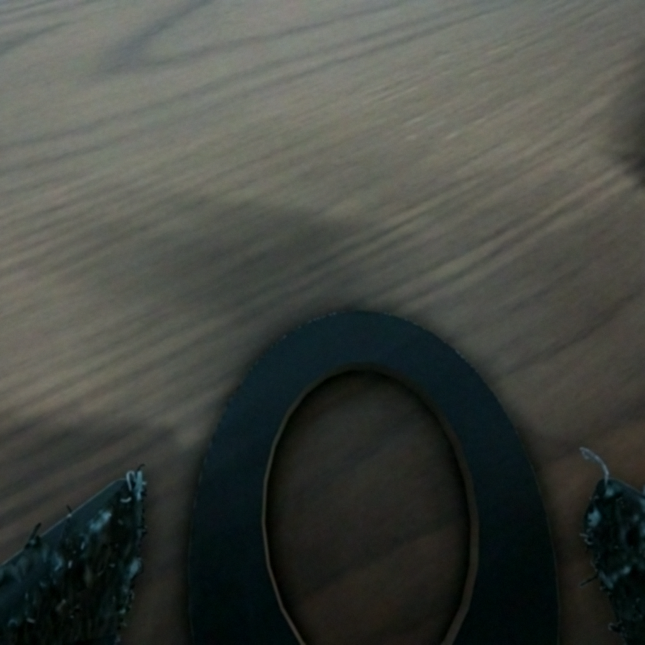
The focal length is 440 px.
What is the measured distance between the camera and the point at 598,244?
0.484 feet

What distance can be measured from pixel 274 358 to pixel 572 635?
0.093 m

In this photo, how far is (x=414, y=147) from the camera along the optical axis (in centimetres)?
16.9

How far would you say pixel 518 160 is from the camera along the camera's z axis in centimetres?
16.6

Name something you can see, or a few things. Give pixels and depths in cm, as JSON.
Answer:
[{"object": "seat", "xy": [239, 612], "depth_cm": 9.2}]

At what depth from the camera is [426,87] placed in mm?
186

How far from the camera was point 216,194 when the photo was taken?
0.515 feet

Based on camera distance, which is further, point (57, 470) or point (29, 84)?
point (29, 84)

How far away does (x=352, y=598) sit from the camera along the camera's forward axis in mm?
100

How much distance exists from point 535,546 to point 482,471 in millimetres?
18

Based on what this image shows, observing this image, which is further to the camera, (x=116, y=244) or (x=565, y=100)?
(x=565, y=100)

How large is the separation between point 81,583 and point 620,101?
238 mm

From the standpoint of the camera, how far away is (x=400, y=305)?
136mm

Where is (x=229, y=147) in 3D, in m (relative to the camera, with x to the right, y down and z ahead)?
(-0.036, -0.067, 0.168)

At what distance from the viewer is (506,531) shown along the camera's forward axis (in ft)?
0.326

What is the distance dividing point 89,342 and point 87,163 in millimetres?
76

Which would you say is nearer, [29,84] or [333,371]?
[333,371]

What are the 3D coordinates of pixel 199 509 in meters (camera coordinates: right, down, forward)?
(-0.028, 0.043, 0.101)
